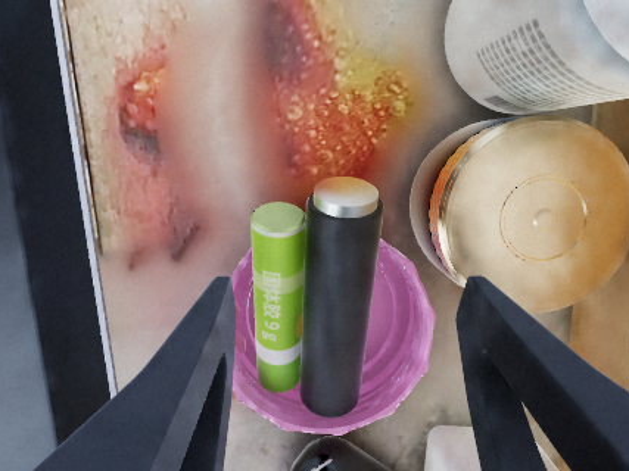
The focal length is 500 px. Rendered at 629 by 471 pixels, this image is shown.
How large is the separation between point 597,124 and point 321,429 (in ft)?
0.438

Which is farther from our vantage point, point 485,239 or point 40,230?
point 40,230

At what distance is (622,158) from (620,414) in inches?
3.55

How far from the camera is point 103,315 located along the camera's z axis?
0.577 ft

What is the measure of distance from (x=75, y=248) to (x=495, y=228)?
0.431 meters

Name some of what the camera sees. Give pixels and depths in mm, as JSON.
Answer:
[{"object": "jar", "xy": [433, 171], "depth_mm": 147}, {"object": "black cylinder", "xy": [354, 243], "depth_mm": 126}, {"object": "green glue stick", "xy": [271, 252], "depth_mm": 132}]

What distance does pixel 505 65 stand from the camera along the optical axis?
0.125m

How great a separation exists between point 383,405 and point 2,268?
1.131 ft

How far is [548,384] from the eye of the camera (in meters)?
0.071

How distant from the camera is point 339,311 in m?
0.138

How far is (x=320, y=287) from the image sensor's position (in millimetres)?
136

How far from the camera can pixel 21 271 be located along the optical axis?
382 mm

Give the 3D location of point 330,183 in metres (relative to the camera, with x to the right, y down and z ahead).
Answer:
(0.004, -0.014, 0.132)

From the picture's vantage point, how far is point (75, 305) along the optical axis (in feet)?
1.497

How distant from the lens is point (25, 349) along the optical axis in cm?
39.3

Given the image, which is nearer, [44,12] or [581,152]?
[581,152]

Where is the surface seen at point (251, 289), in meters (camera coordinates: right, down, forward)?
(-0.022, 0.018, 0.170)

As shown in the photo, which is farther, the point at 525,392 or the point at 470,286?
the point at 470,286
